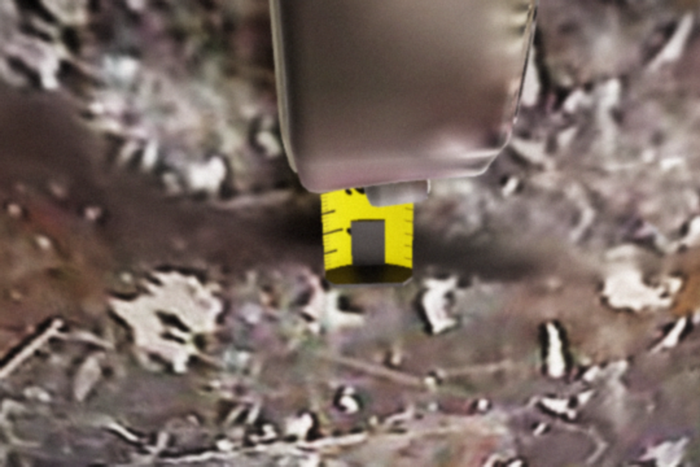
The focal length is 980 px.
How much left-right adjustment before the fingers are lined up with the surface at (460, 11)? 0.4 inches to the right
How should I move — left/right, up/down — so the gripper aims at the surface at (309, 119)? 0.3 inches to the left, 0.1 inches up
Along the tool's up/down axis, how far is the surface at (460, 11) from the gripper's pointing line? 0.7 inches up
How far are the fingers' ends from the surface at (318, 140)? ~1.6 inches
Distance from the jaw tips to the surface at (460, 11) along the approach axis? ~1.5 inches
